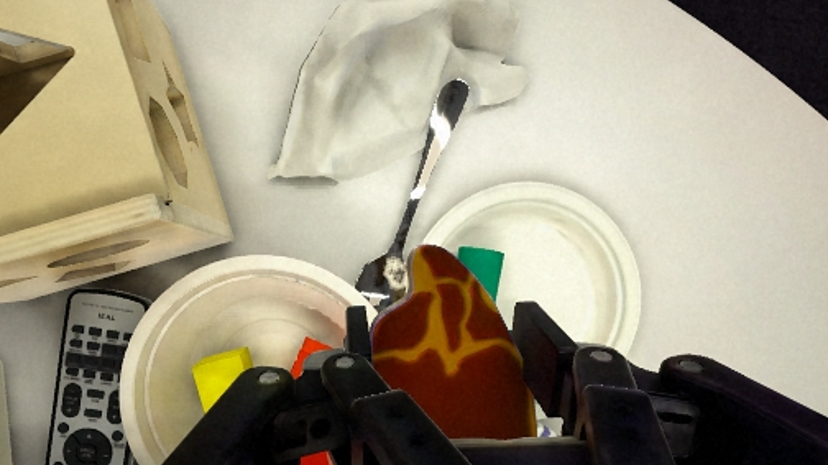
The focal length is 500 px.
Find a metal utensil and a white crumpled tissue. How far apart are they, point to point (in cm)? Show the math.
Metal utensil: pixel (373, 280), depth ~ 32.6 cm
White crumpled tissue: pixel (360, 81), depth ~ 30.1 cm
Difference in the image plane ~ 11.9 cm
Depth difference = 32.6 - 30.1 = 2.5 cm
Straight-line distance = sqrt(difference in the image plane**2 + depth difference**2) = sqrt(11.9**2 + 2.5**2) = 12.2 cm
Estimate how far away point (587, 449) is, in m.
0.09
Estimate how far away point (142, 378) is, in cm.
27.3
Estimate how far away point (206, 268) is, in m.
0.26
